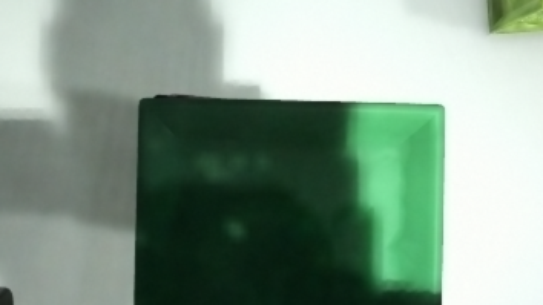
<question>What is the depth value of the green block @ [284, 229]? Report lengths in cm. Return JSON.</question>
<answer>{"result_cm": 11.7}</answer>
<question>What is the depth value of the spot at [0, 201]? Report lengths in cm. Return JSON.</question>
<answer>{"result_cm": 32.1}</answer>
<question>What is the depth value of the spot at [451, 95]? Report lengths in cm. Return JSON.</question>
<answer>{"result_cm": 34.0}</answer>
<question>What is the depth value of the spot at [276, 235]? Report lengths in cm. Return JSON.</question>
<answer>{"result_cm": 11.7}</answer>
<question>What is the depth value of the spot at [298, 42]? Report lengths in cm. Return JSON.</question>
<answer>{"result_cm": 33.6}</answer>
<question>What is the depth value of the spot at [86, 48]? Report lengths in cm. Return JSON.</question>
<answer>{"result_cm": 32.8}</answer>
